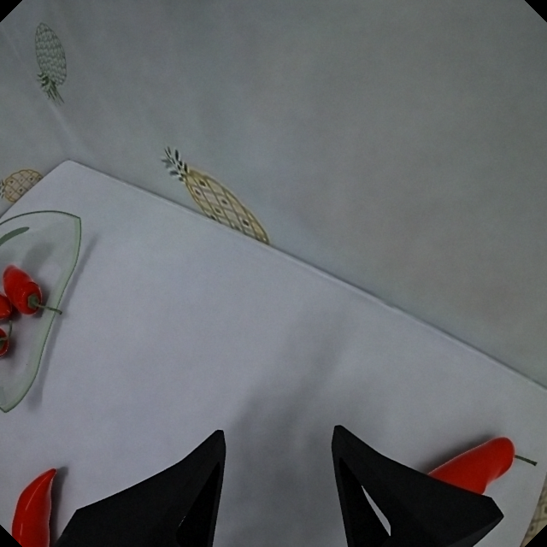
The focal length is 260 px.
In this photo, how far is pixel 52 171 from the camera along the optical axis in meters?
0.400

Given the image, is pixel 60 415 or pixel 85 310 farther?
pixel 85 310

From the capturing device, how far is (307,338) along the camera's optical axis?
21.1 cm

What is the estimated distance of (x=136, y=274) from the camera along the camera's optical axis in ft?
0.801

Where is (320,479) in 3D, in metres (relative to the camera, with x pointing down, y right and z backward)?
(0.152, 0.035, -0.144)

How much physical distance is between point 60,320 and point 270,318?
0.232 metres

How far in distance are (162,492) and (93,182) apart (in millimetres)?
473

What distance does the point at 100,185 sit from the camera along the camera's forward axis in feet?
1.127

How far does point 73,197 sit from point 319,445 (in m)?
0.489

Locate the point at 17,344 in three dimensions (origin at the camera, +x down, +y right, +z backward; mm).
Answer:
(84, -302, -184)

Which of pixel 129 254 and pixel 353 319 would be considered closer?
pixel 353 319

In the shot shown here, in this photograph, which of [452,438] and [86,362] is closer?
[452,438]

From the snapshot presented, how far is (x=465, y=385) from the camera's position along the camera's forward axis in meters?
0.178

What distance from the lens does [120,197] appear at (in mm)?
321

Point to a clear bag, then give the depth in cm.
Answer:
(16, 238), 26.0 cm

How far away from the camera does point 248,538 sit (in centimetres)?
11.5

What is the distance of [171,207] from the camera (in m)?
0.304

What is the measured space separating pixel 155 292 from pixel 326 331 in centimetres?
16.7

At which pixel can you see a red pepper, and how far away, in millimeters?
(479,459), 110 millimeters
